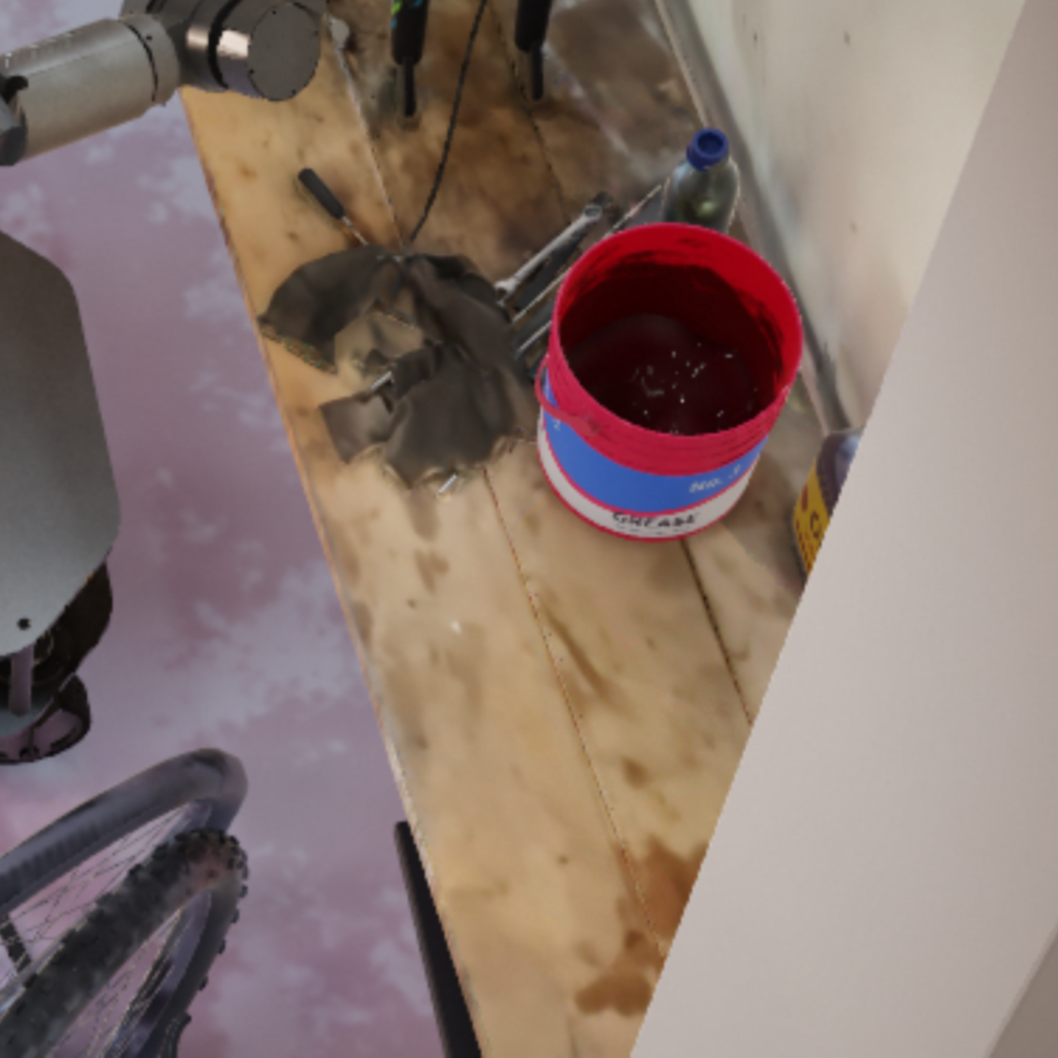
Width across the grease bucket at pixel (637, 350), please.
19 centimeters

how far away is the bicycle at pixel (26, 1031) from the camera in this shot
392 centimeters

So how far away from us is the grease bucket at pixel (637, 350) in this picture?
387 centimeters

